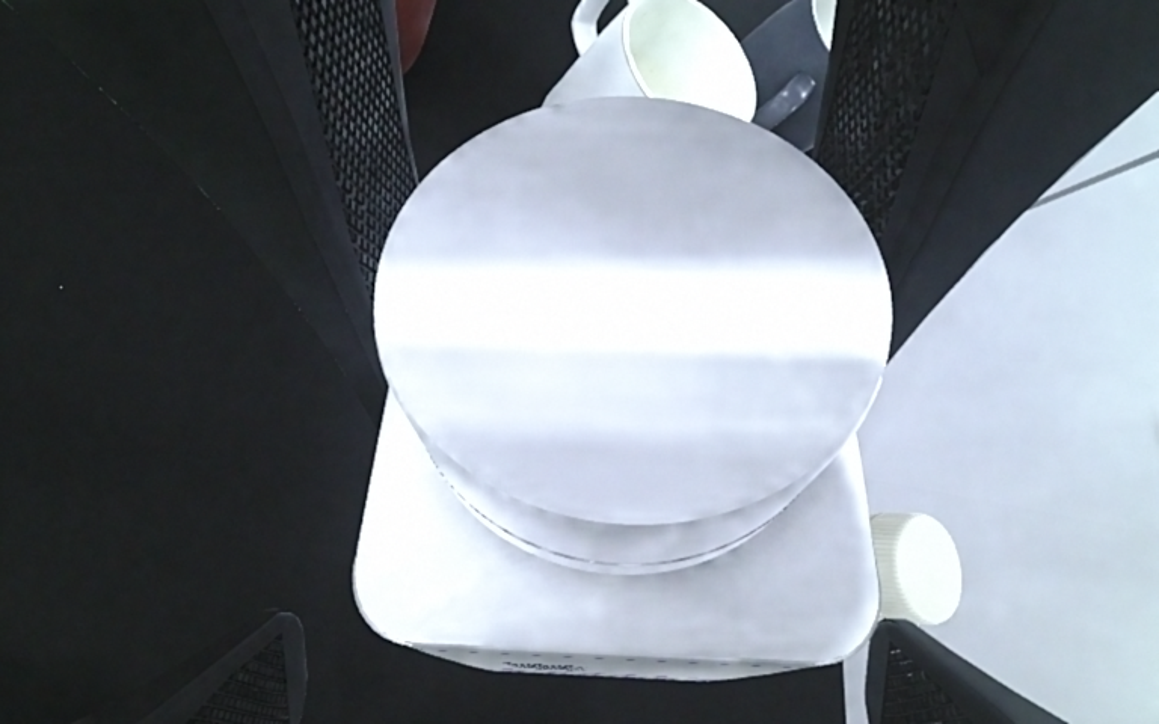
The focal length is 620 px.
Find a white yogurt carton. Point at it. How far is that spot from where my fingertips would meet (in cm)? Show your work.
Where the fingertips would meet: pixel (590, 654), depth: about 11.1 cm
White yogurt carton: pixel (660, 519), depth: about 3.9 cm
Ahead = object depth - fingertip depth = 3.9 - 11.1 = -7.2 cm
Right of the fingertips: about 0.3 cm
Down from the fingertips: about -4.3 cm
Total distance = sqrt(ahead^2 + right^2 + down^2) = sqrt((-7.2)^2 + 0.3^2 + (-4.3)^2) = 8.4 cm
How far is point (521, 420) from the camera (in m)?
0.04
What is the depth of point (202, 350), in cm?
25.2
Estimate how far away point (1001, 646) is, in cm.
30.9
